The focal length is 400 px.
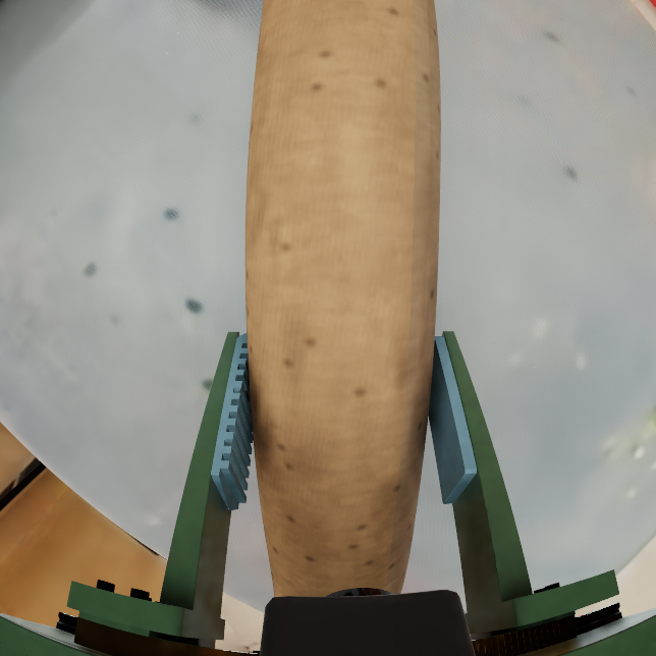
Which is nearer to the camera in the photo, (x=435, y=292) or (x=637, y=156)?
(x=435, y=292)

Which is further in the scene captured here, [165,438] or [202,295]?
[165,438]

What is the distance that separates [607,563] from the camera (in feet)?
0.97

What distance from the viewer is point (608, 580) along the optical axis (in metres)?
0.06

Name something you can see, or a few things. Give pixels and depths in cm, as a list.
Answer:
- long brown yam root (362,15): 7.4 cm

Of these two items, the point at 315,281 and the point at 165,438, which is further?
the point at 165,438

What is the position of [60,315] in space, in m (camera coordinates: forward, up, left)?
(0.217, 0.007, 0.174)

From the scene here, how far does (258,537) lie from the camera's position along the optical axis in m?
0.26

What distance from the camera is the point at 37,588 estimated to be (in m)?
0.73

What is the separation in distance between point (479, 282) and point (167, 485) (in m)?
0.24

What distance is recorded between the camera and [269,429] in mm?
104

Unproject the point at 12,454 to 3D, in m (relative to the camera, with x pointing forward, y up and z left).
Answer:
(0.871, -0.387, 0.935)

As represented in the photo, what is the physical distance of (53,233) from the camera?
20.4 cm

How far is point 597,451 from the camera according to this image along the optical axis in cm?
25.6

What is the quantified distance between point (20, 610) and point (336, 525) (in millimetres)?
1204

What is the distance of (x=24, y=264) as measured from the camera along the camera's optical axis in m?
0.21

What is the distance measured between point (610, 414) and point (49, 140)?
44.6 cm

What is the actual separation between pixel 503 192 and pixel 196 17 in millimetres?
215
